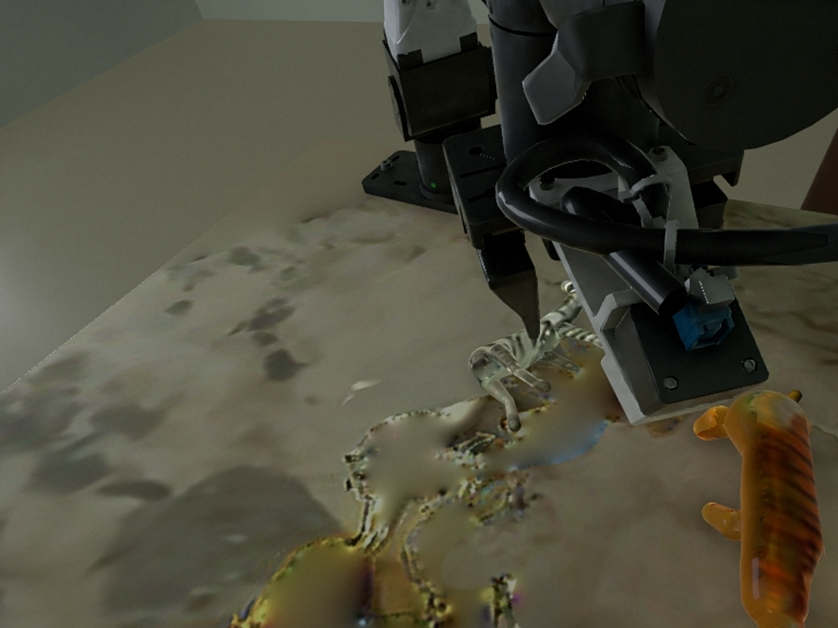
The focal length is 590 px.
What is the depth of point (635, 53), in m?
0.108
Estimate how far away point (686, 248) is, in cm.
15.3
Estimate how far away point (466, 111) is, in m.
0.472
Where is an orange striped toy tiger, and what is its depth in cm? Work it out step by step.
Pixel: (776, 436)
Edge pixels: (703, 517), (818, 504)
Size in the image = √((818 - 703)² + (517 - 504)²) = 116 px
Physical size ≈ 5.1 cm
Depth = focal length × physical size / size in the image = 590 × 5.1 / 116 = 25.9 cm
